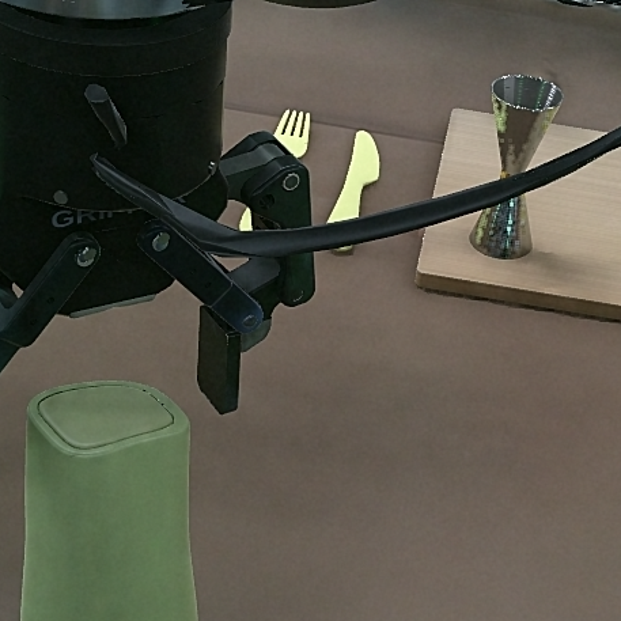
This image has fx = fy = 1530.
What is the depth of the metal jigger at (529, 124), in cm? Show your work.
True size: about 5.4 cm
Edges: (525, 74), (533, 156)
Size in pixels = sqrt((533 - 525)^2 + (156 - 74)^2) = 82 px
Distance from the camera = focal length * true size / size in pixels = 1530 * 5.4 / 82 = 100.8 cm
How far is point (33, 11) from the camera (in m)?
0.42
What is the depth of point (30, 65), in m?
0.42
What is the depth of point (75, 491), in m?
0.53
